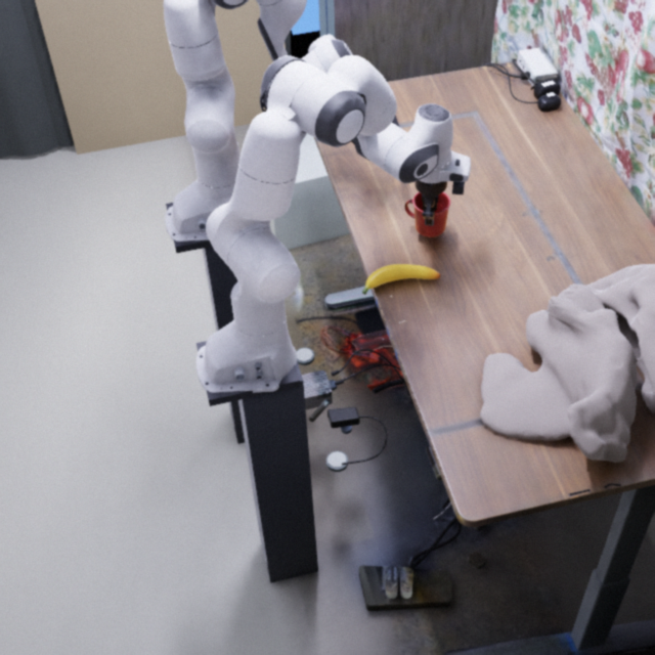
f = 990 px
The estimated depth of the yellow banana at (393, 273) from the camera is 237 centimetres.
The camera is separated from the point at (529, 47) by 303 centimetres.
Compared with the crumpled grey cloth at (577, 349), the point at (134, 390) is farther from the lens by 124 centimetres.
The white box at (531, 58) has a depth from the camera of 293 centimetres.
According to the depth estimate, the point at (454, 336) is 227 centimetres from the camera.
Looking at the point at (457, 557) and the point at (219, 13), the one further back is the point at (219, 13).
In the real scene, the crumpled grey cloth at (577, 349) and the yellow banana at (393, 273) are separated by 50 centimetres, point to point.
